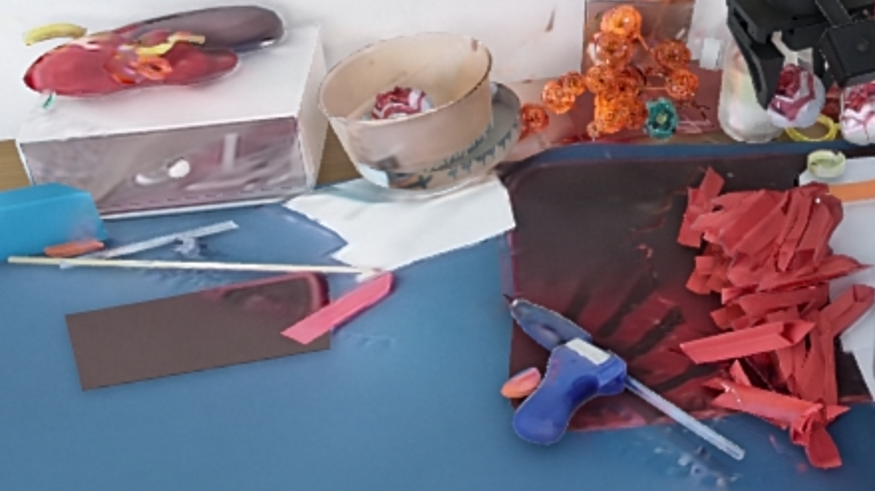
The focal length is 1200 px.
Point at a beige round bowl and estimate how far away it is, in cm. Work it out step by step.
Position in the image: (428, 148)
Opposite edges: (318, 102), (490, 102)
Span in pixels = 490 − 318 = 172 px
Real span ≈ 15.6 cm
Depth = focal length × real span ÷ span in pixels = 1200 × 15.6 ÷ 172 = 108.8 cm
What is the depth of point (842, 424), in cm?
87.0
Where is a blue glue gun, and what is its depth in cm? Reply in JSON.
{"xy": [575, 376], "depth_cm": 88.1}
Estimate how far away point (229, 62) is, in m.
1.13
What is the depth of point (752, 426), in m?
0.87
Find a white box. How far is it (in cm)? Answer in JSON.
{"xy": [215, 152], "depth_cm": 108.5}
